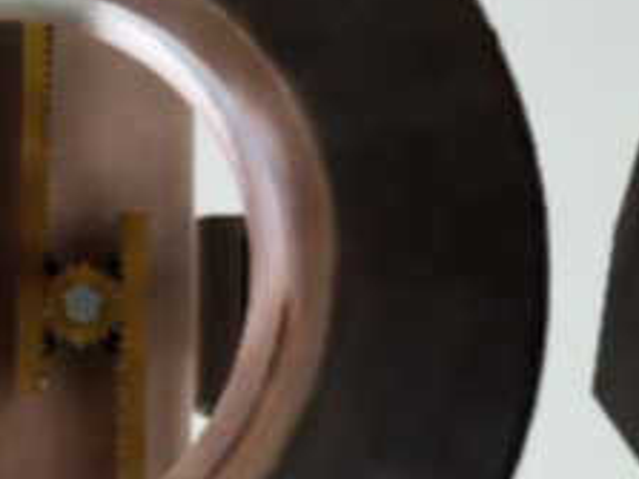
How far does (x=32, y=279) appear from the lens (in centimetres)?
17.3

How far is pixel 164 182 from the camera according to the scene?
18.5cm

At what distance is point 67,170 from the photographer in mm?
182

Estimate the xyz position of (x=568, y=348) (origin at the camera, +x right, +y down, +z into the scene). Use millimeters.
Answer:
(200, 89, 1171)

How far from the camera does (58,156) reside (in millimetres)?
182

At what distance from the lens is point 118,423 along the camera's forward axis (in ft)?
0.59

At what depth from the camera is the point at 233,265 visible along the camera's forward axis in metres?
0.20

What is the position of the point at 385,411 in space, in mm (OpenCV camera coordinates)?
(4, 11, 87)

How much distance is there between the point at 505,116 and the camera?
0.09m

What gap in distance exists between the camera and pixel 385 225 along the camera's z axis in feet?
0.29

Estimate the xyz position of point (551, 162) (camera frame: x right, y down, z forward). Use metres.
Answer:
(0.176, -0.060, 1.101)

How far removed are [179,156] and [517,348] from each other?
102mm

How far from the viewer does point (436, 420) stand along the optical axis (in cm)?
8.8
